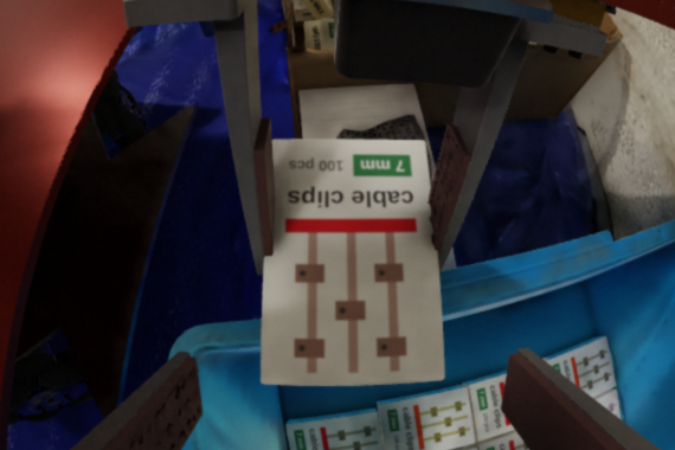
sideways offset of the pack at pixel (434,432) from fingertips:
Right by 3.6 inches.
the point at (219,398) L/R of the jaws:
Left.
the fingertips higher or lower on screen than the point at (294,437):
Higher.
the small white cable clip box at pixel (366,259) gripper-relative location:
Right by 0.2 inches / up by 1.2 inches / forward by 1.5 inches.
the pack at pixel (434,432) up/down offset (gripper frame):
Down by 7.7 inches.
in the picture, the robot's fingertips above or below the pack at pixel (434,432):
Above.
